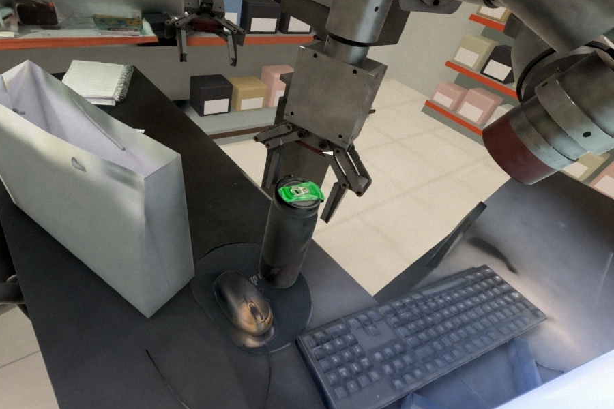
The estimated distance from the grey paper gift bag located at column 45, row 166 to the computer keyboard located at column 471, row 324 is 67.5 centimeters.
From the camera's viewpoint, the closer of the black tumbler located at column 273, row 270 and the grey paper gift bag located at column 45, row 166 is the grey paper gift bag.
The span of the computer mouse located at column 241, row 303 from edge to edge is 6.0 centimeters.
